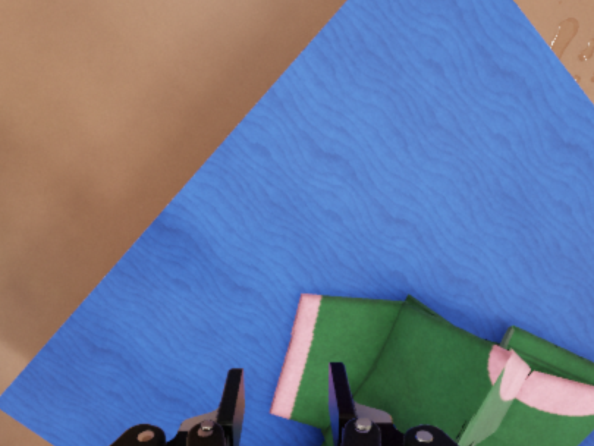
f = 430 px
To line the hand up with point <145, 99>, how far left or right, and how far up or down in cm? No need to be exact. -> left by 12, up by 13
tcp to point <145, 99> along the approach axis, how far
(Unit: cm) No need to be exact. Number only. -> 23
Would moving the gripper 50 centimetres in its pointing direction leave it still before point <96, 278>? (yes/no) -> No.
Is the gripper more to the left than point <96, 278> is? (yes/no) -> No.
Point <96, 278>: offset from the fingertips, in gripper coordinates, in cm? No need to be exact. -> left by 18, down by 3, forward by 23
